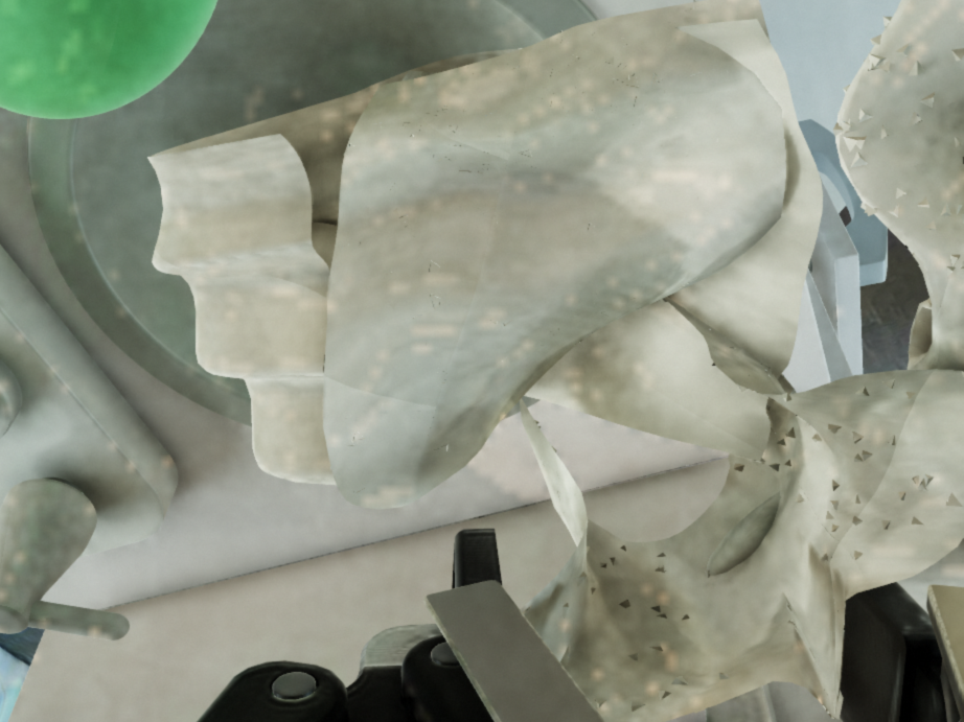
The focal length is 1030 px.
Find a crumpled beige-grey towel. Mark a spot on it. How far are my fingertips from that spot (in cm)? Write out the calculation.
Where the fingertips would meet: at (643, 572), depth ≈ 17.0 cm
Crumpled beige-grey towel: at (549, 196), depth ≈ 15.3 cm
Ahead = object depth - fingertip depth = 15.3 - 17.0 = -1.7 cm
Right of the fingertips ≈ -1.8 cm
Down from the fingertips ≈ -6.0 cm
Straight-line distance = sqrt(ahead^2 + right^2 + down^2) = sqrt((-1.7)^2 + (-1.8)^2 + (-6.0)^2) = 6.5 cm
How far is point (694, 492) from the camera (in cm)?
31.6
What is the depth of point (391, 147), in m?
0.157
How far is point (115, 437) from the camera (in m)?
0.310
